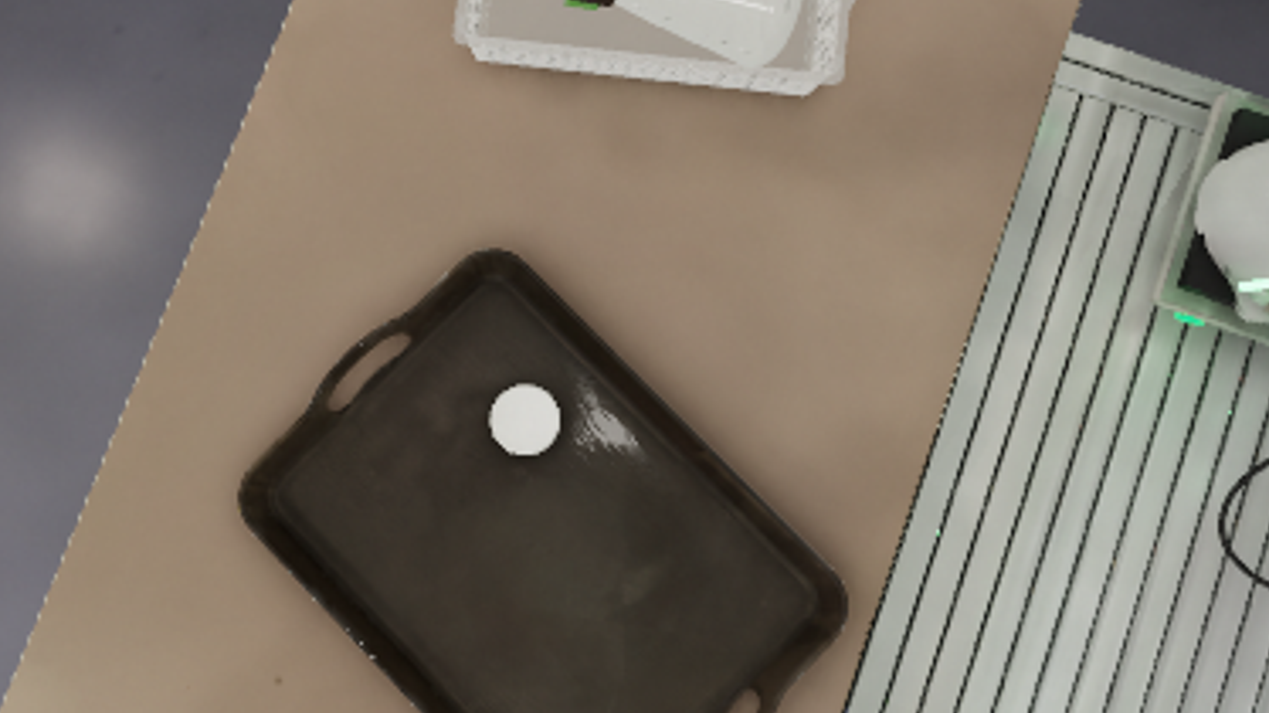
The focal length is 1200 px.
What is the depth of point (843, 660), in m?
0.905
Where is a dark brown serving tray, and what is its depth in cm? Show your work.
Position in the image: (653, 636)
Endpoints: (406, 695), (681, 419)
Size in the image = √((681 - 406)² + (695 - 419)²) = 390 px
Actual size ≈ 29.0 cm
Depth = focal length × actual size / size in the image = 1200 × 29.0 / 390 = 89.2 cm
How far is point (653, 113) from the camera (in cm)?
96.0
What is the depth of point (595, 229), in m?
0.950
